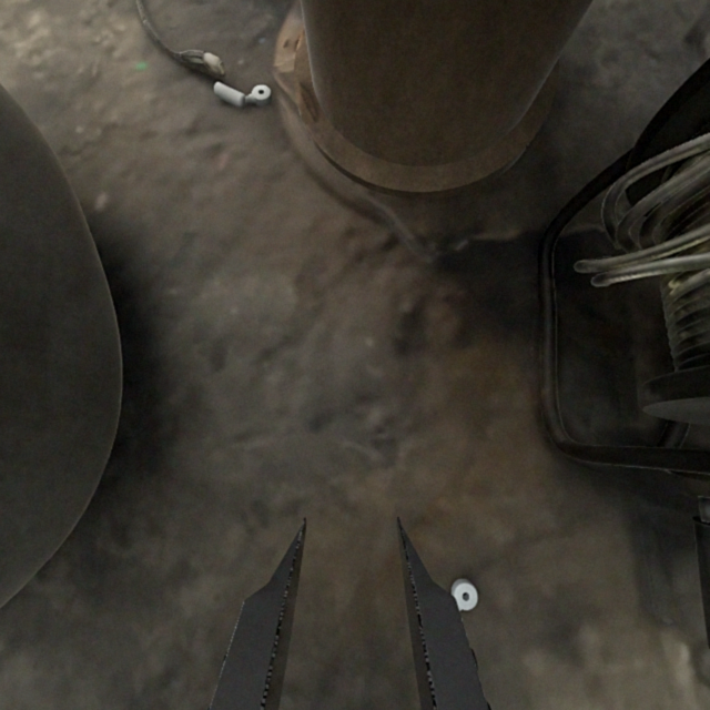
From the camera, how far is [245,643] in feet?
0.243

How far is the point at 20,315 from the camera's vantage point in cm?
17.1

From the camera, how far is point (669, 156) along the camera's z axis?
0.201 metres

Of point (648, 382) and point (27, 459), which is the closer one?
point (27, 459)

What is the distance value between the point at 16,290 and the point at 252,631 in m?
0.226

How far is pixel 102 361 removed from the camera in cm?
22.3

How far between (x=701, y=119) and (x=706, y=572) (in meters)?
0.316

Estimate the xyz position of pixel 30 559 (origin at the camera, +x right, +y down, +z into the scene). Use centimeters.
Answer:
(-21.5, 13.6, 19.5)

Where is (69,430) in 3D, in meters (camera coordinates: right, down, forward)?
(-0.187, 0.050, 0.193)

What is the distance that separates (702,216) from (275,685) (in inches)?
12.81

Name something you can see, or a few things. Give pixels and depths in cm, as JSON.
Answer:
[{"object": "cable reel", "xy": [676, 153], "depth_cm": 19.8}]

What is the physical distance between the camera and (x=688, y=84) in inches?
7.47

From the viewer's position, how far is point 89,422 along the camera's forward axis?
8.18 inches

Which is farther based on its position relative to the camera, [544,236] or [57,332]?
[544,236]

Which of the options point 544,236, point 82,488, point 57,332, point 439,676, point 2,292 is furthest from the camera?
point 544,236

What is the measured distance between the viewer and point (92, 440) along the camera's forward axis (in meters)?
0.212

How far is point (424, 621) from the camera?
0.257 feet

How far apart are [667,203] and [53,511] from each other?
18.27 inches
